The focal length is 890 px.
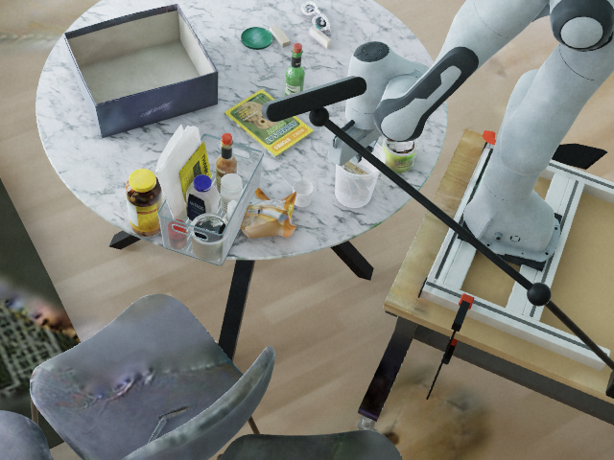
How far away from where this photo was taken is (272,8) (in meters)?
2.479

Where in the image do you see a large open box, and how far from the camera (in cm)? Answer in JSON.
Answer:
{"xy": [115, 77], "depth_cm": 226.9}

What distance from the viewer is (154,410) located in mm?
2060

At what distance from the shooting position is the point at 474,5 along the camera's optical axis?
1.576 meters

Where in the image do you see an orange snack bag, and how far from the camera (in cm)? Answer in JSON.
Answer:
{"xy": [271, 212], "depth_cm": 195.4}

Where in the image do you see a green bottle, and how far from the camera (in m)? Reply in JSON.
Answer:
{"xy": [293, 82], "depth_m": 2.198}

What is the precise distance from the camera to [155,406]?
6.776 ft

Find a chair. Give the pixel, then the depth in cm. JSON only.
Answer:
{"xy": [129, 397], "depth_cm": 206.5}

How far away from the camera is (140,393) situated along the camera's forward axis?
6.812 ft

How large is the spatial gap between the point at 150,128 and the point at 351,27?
656 millimetres

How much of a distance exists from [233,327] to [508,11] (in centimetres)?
136.5

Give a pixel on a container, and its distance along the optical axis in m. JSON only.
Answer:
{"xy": [222, 244], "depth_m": 1.888}

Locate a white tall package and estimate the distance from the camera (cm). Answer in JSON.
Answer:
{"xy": [164, 170], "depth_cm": 184.1}

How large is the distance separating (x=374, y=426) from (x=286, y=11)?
1186 mm

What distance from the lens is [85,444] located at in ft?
6.455

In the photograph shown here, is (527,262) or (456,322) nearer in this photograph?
(456,322)

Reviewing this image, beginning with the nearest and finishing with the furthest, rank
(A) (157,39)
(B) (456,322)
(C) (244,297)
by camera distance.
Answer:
1. (B) (456,322)
2. (A) (157,39)
3. (C) (244,297)

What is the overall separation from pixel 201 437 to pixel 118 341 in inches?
19.95

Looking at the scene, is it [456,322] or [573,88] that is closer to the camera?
[573,88]

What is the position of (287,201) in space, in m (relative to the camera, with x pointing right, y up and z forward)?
(-0.044, 0.064, 2.013)

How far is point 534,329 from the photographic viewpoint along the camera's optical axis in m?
1.908

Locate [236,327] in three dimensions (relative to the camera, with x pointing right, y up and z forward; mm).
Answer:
(-205, -283, 2590)

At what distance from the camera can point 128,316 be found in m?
2.179
